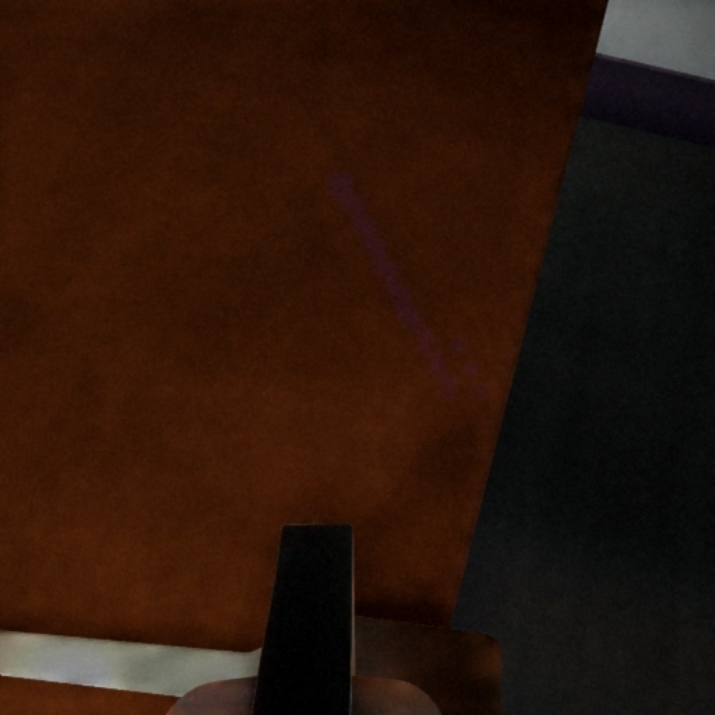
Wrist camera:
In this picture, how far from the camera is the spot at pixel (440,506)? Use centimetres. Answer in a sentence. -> The spot at pixel (440,506) sits 13.2 cm from the camera.
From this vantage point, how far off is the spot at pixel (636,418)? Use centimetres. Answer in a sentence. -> Looking through the camera, the spot at pixel (636,418) is about 73.4 cm away.
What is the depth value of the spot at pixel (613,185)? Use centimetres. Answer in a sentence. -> The spot at pixel (613,185) has a depth from the camera of 86.9 cm.
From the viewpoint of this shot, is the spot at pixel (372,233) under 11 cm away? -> No
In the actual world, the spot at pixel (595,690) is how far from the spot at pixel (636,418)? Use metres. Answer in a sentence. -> Between the spot at pixel (595,690) and the spot at pixel (636,418), the distance is 0.278 m.
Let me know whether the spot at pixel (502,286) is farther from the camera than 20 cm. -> No
